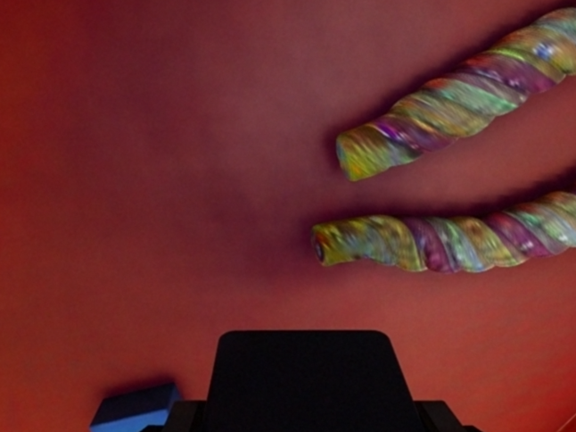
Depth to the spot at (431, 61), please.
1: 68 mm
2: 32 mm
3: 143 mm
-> 3
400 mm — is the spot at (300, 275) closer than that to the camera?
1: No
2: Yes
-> 2
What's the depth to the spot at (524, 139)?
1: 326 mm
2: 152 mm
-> 2
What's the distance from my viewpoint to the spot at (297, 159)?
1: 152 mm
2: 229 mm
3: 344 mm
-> 1
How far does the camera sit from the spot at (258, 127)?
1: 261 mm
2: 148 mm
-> 2
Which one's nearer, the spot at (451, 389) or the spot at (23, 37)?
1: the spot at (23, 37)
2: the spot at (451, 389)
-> 1
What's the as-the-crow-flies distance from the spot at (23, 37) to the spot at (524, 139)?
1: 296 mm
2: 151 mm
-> 2
